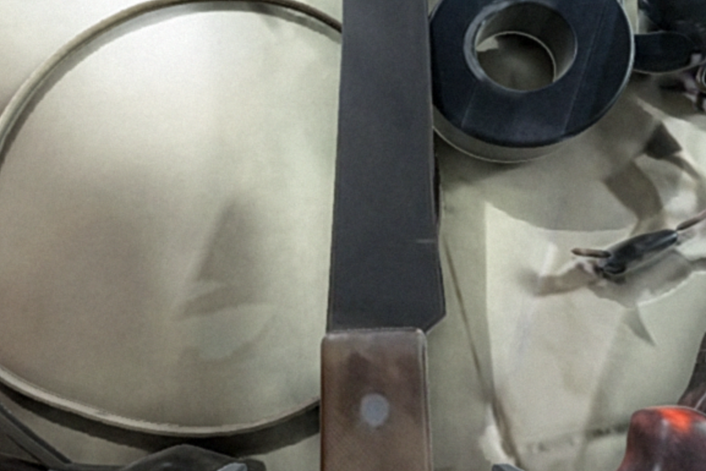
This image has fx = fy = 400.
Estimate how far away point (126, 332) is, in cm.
12.3
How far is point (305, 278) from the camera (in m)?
0.130
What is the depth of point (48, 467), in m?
0.098
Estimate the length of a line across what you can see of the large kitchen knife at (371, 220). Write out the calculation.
Real size ≈ 3.1 cm
Edges: (332, 219), (437, 222)
Size in the image = √((437 - 332)² + (222 - 219)²) = 105 px
